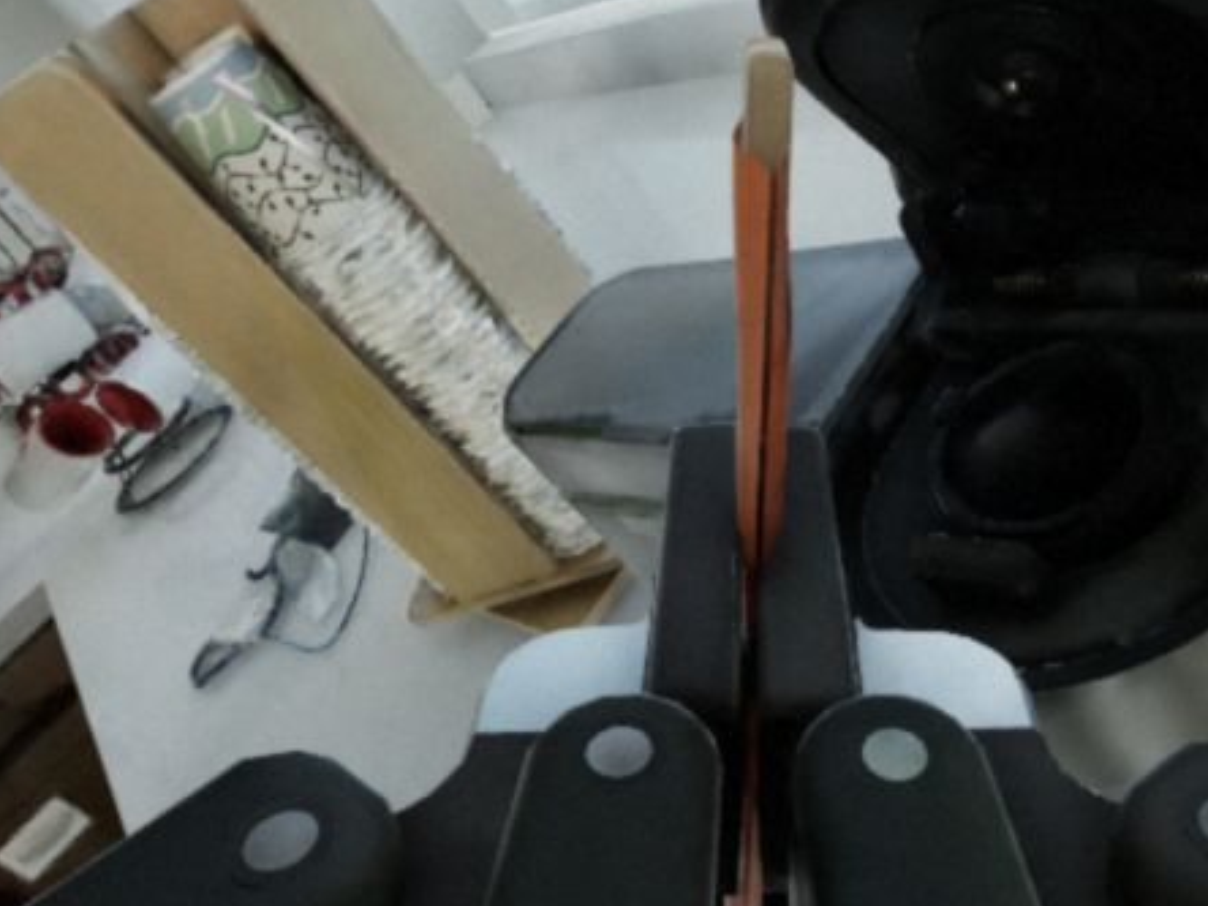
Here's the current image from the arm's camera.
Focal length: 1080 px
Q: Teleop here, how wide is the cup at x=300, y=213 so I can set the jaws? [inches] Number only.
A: 3
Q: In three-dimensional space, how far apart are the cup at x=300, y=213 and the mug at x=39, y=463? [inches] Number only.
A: 36
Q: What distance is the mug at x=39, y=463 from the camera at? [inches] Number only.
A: 50
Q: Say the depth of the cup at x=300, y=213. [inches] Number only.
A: 24
